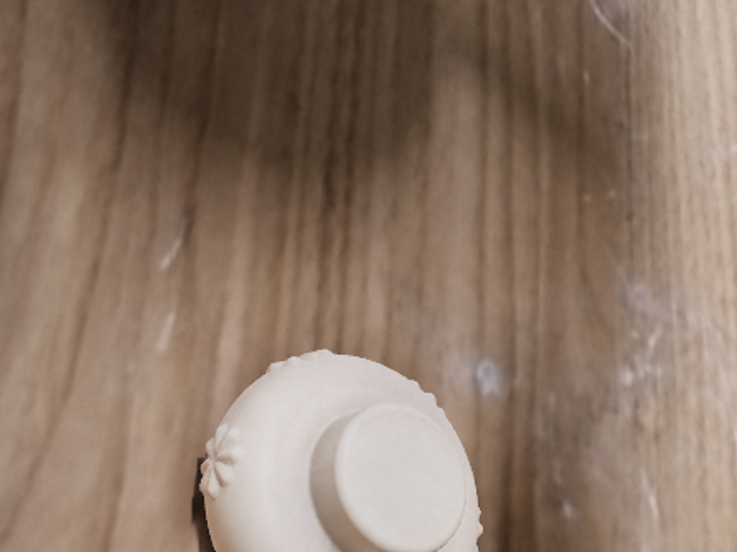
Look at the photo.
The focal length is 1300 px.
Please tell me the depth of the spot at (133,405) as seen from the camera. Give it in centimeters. 22 cm
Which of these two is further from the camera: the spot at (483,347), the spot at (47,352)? the spot at (483,347)
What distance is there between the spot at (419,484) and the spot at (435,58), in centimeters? 11 cm
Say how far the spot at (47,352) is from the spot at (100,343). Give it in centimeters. 1 cm
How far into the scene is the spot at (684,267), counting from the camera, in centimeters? 31 cm
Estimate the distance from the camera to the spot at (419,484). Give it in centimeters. 21 cm
